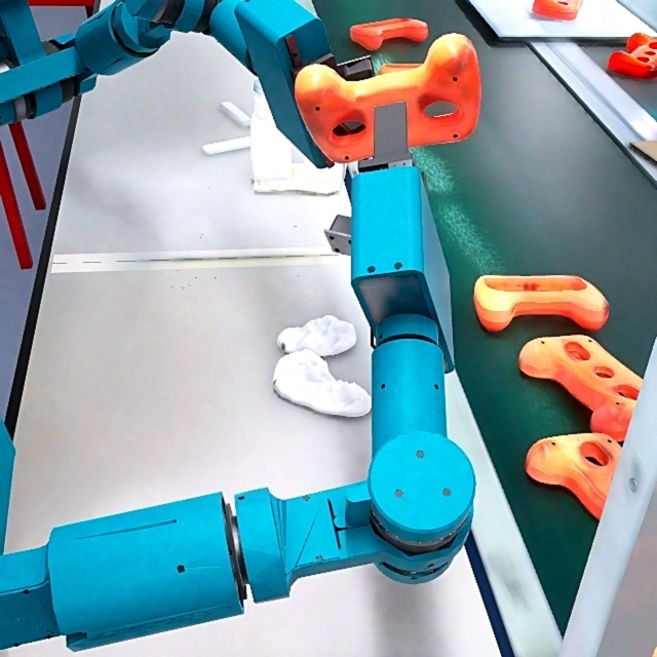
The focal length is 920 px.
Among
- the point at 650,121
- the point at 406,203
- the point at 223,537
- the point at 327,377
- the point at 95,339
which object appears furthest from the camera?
the point at 650,121

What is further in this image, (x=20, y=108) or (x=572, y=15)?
(x=572, y=15)

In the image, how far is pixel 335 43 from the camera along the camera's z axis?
1.717 meters

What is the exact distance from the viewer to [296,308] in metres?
1.009

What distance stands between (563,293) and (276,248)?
1.116 ft

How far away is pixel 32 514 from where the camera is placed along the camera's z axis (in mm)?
754

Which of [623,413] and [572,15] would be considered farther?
[572,15]

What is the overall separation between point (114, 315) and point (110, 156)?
38.9cm

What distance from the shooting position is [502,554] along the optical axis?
74.0 centimetres

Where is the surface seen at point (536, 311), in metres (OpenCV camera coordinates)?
(0.225, -0.018, 0.996)

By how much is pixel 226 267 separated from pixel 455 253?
27.9 centimetres

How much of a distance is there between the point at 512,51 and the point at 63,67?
93.1 centimetres

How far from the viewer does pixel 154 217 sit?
1158 millimetres

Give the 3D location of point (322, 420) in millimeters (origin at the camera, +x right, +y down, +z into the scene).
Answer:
(-5, 86, 863)

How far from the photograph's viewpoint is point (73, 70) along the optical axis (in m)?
1.113

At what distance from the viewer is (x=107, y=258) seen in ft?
3.526

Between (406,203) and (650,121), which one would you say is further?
(650,121)

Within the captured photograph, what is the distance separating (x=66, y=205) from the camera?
1171 millimetres

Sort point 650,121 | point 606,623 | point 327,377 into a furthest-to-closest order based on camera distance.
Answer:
point 650,121
point 327,377
point 606,623

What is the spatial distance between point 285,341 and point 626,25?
4.092 feet

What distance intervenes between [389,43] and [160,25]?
0.862 metres

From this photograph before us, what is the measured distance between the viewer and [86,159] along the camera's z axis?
4.196 ft

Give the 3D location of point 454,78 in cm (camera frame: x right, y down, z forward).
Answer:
(9.2, -18.3, 67.5)
